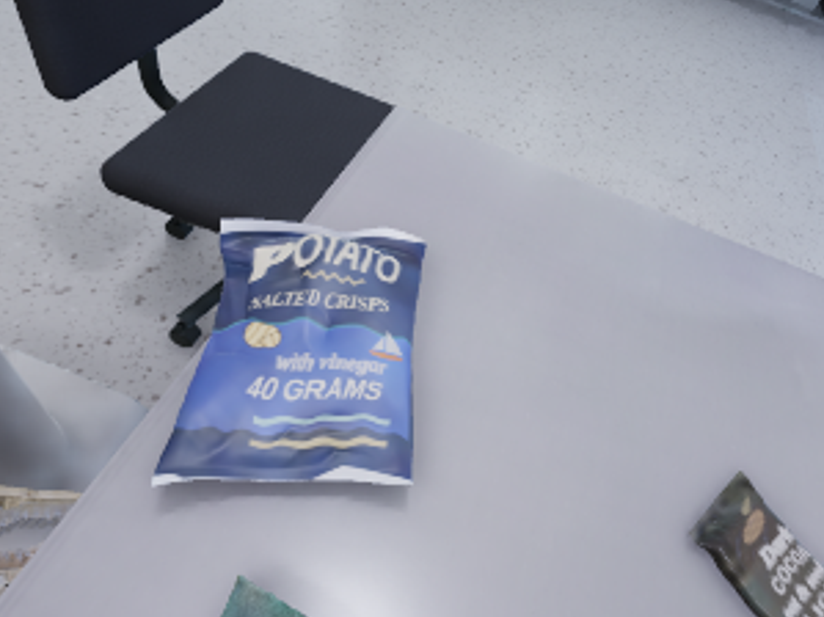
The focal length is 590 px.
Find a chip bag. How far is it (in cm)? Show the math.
Position in the image: (348, 337)
Edges: (282, 481), (297, 223)
Apparent span = sqrt((297 - 282)**2 + (481 - 223)**2) = 258 px
True span ~ 17.6 cm
Distance = focal length * true span / apparent span = 590 * 17.6 / 258 = 40.2 cm
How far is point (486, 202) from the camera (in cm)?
55.9
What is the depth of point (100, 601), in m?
0.292
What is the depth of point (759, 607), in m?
0.364
